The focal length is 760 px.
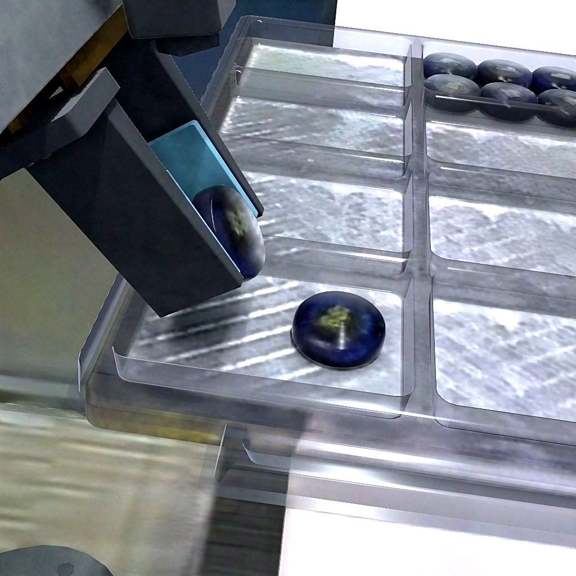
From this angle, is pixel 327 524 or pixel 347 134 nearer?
pixel 327 524

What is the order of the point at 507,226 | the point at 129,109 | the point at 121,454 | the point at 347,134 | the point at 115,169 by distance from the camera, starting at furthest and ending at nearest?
the point at 121,454, the point at 347,134, the point at 507,226, the point at 129,109, the point at 115,169

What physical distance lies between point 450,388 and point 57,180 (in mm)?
137

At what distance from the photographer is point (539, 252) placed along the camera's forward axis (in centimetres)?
31.1

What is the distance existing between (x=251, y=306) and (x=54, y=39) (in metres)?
0.13

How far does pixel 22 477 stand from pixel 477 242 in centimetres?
103.4

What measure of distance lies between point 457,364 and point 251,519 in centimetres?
95.5

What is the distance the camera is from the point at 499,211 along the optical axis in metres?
0.33

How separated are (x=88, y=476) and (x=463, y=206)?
989 mm

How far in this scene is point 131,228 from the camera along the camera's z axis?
0.700 feet

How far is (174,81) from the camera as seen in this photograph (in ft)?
0.75

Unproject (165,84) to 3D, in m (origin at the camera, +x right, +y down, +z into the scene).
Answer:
(-0.037, -0.061, 0.230)

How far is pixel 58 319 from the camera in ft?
3.72

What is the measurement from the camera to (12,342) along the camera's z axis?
46.11 inches

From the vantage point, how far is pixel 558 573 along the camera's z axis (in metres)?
0.21

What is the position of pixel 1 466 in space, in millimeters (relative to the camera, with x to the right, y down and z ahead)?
(-443, 277, 1185)

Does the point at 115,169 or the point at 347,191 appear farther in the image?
the point at 347,191

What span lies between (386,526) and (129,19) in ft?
0.50

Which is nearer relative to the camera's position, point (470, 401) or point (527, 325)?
point (470, 401)

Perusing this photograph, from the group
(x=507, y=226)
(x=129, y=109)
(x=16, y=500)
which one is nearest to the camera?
(x=129, y=109)

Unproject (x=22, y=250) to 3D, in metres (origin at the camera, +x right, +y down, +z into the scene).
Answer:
(-0.367, -0.052, 1.056)

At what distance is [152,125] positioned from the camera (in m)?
0.24

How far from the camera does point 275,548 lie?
43.93 inches
